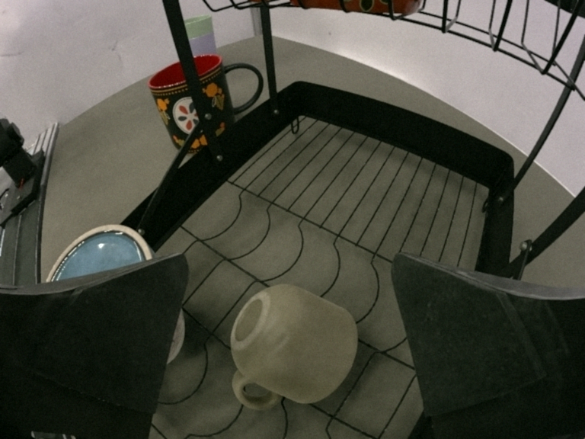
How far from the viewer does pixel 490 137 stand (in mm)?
343

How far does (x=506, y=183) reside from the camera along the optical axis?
0.666 feet

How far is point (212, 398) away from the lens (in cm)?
17.3

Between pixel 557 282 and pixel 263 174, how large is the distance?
0.38 metres

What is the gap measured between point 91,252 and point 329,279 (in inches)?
7.40

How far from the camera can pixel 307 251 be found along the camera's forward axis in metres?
0.25

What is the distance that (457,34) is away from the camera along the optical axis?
89mm

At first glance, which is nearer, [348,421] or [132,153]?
[348,421]

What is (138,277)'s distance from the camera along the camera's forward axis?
0.07 metres

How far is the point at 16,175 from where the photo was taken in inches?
12.82

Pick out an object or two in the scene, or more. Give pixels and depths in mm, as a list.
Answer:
- beige cup (316, 337): 125 mm
- black dish rack (292, 103): 323 mm

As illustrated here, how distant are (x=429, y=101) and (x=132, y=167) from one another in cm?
51.3

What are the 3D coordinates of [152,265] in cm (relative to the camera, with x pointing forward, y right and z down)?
(7.5, -4.3, 1.4)

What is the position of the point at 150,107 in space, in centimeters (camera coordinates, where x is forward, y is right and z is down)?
(47.8, -30.1, -23.8)

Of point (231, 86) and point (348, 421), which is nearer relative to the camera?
point (348, 421)

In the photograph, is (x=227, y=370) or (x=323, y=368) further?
(x=227, y=370)

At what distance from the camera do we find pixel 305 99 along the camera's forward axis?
326 millimetres

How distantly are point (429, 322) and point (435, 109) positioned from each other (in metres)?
0.44
